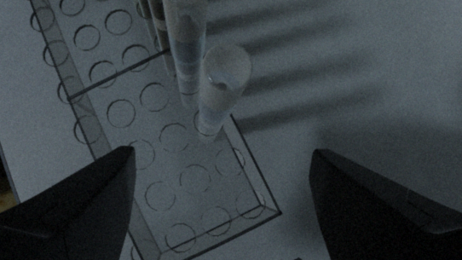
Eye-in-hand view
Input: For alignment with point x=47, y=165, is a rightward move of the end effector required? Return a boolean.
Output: false
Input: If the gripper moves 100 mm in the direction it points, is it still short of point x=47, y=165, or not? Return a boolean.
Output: false
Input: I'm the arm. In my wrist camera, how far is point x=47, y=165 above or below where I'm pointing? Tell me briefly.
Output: A correction of 49 mm down.
